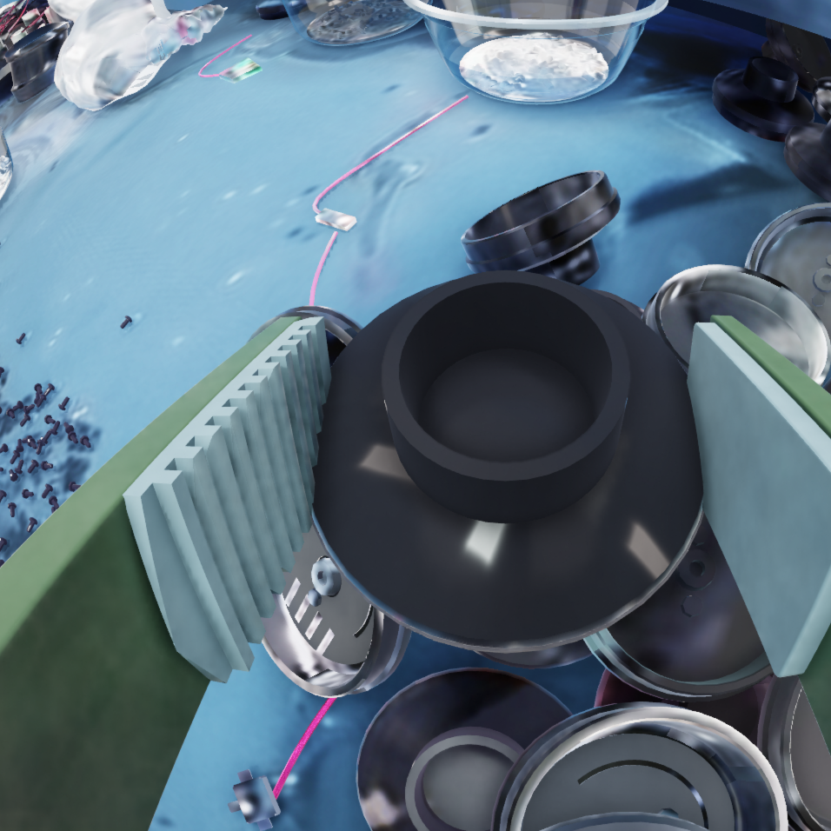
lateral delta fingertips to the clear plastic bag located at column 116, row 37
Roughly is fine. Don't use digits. Left: twenty-seven centimetres
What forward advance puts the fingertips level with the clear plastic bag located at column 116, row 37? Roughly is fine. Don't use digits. Twenty-eight centimetres
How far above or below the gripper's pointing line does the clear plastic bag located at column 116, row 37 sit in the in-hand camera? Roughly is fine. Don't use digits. Up: fifteen centimetres
